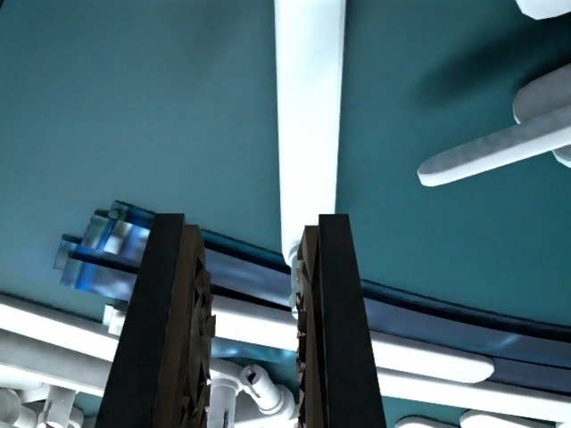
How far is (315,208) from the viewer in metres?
0.16

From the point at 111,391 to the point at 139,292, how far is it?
1.3cm

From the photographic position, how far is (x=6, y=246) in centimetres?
17.7

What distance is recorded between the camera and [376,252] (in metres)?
0.18

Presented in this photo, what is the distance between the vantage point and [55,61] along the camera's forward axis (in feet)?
0.44

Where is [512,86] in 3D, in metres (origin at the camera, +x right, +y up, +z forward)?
(0.048, 0.027, 0.137)

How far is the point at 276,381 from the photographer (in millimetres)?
229

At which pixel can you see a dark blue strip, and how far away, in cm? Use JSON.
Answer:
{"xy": [407, 320], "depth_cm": 19.3}

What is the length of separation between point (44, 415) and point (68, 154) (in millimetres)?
94

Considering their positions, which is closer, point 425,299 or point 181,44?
point 181,44

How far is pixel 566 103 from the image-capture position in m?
0.13

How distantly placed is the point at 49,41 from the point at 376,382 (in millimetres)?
99

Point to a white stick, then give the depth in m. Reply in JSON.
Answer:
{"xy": [434, 365], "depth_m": 0.204}

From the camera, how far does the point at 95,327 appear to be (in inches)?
7.88

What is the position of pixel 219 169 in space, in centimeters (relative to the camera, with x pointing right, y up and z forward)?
(-1.6, 1.1, 15.6)

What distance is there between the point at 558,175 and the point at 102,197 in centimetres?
11.2

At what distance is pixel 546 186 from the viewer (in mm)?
158

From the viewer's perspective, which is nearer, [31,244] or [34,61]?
[34,61]

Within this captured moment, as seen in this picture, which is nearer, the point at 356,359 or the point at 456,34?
the point at 356,359
